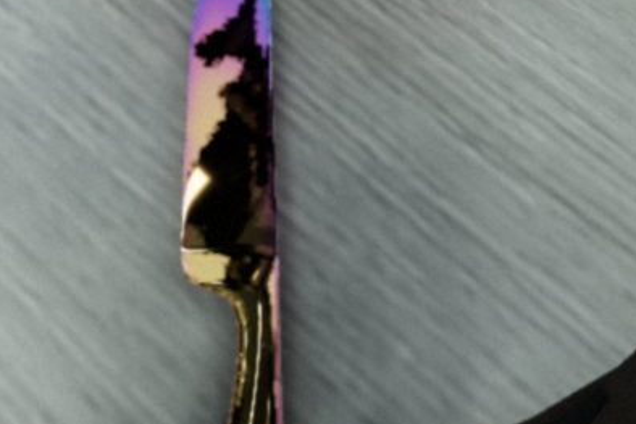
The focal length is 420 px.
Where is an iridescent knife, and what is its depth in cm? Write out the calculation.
Location: (226, 44)
Edges: (182, 219), (275, 215)
Size in pixels = √((275 − 182)² + (219 − 215)²) = 93 px
Physical size ≈ 1.9 cm
Depth = focal length × physical size ÷ size in pixels = 420 × 1.9 ÷ 93 = 8.6 cm
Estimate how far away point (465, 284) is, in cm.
8.4
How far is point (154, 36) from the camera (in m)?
0.10
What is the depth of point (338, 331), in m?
0.08
